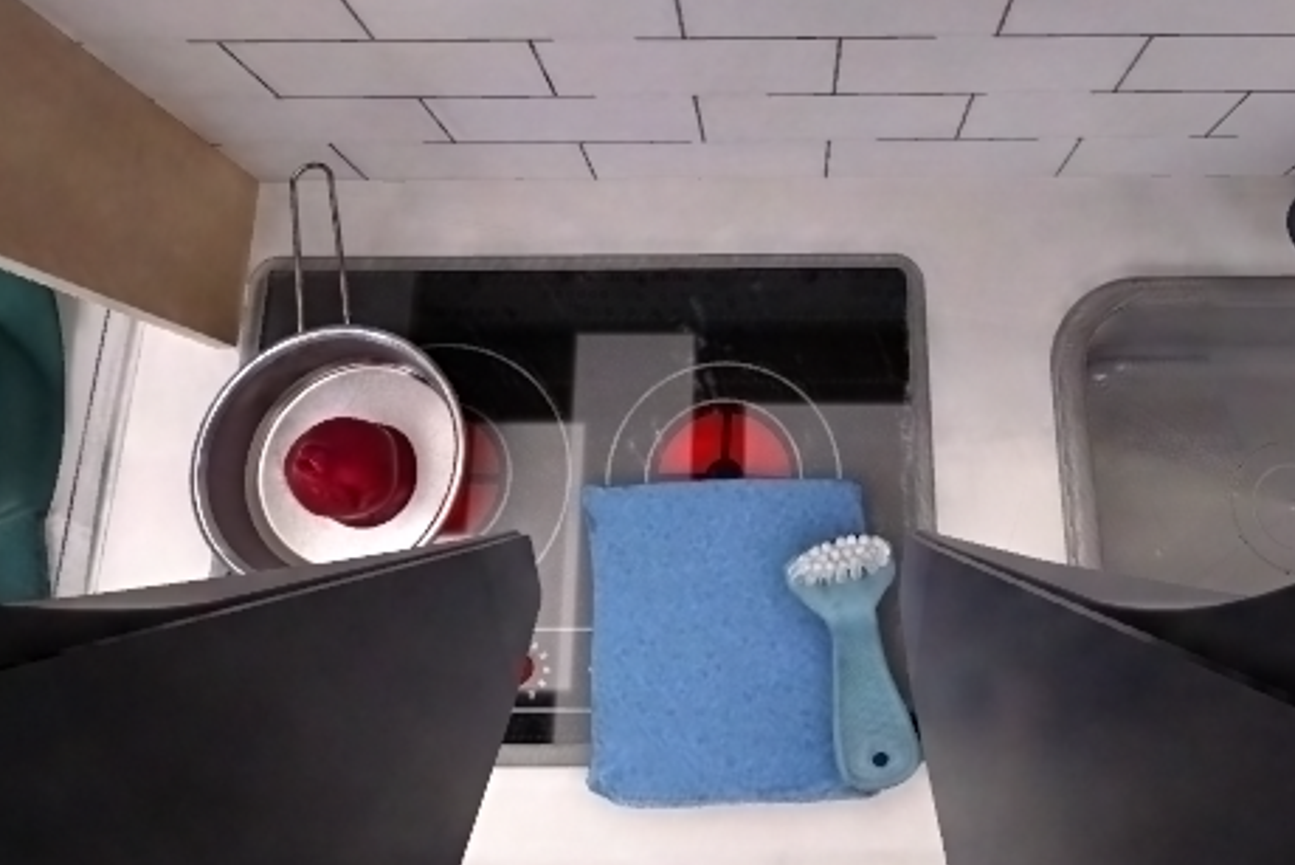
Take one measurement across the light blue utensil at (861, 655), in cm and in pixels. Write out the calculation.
Physical size ≈ 8.8 cm
Endpoints: (831, 535), (894, 785)
Size in pixels = √((894 − 831)² + (785 − 535)²) = 258 px
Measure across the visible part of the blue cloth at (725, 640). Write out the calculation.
Physical size ≈ 11.4 cm
Endpoints: (718, 479), (734, 805)
Size in pixels = √((734 − 718)² + (805 − 479)²) = 326 px
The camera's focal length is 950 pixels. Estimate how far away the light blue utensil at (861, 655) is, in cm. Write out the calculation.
Depth = focal length × physical size / size in pixels = 950 × 8.8 / 258 = 32.4 cm
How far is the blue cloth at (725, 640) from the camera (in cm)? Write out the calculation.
Depth = focal length × physical size / size in pixels = 950 × 11.4 / 326 = 33.2 cm
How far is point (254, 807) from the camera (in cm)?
5.7
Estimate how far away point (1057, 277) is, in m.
0.398
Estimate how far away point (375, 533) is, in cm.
36.6
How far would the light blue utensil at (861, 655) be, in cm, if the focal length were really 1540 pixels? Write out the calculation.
Depth = focal length × physical size / size in pixels = 1540 × 8.8 / 258 = 52.5 cm
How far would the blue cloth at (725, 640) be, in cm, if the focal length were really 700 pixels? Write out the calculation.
Depth = focal length × physical size / size in pixels = 700 × 11.4 / 326 = 24.5 cm
